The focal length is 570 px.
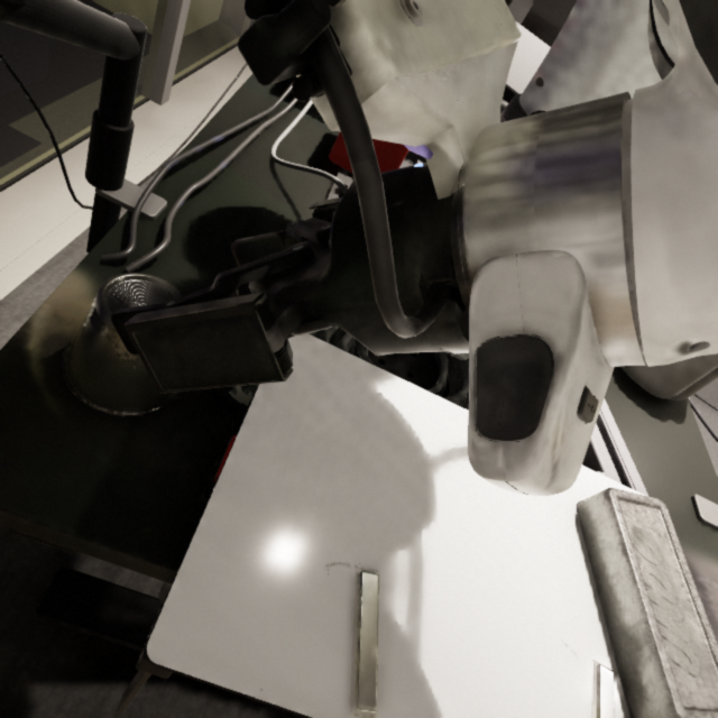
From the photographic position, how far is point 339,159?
2.008 ft

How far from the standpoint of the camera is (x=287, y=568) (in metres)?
0.268

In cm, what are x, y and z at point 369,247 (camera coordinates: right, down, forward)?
(0.3, -2.6, 13.4)

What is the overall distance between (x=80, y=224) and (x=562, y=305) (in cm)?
153.5

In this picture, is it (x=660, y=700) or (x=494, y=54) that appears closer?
(x=494, y=54)

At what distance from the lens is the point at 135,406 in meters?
0.332

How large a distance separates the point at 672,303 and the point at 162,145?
193.6 cm

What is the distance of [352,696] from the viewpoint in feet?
0.809

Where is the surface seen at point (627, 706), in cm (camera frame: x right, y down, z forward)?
(14.2, 18.4, 30.1)

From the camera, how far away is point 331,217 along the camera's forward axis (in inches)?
12.38

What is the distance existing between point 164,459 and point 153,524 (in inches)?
1.56

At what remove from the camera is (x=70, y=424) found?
0.316 m

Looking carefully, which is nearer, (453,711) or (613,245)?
(613,245)

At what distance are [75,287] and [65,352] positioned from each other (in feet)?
0.191

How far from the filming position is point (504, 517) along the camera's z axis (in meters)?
0.343

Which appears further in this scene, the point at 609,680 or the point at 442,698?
the point at 609,680

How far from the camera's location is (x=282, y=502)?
286 mm
